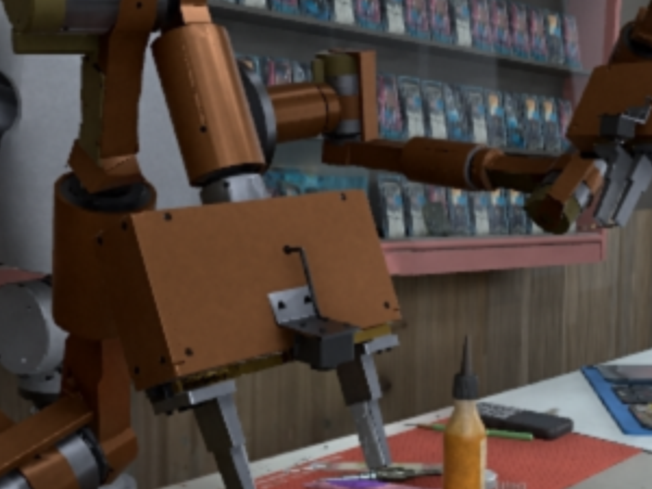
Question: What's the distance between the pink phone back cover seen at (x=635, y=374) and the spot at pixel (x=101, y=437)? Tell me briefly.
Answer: About 0.676 meters, straight-line.

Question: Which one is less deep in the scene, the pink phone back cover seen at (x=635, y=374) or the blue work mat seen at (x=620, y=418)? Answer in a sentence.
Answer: That's the blue work mat.

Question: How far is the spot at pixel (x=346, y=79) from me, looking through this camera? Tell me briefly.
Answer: Estimated at 1.383 meters.

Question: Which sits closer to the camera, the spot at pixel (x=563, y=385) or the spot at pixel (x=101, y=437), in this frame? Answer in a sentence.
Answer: It looks like the spot at pixel (x=101, y=437) is nearer.

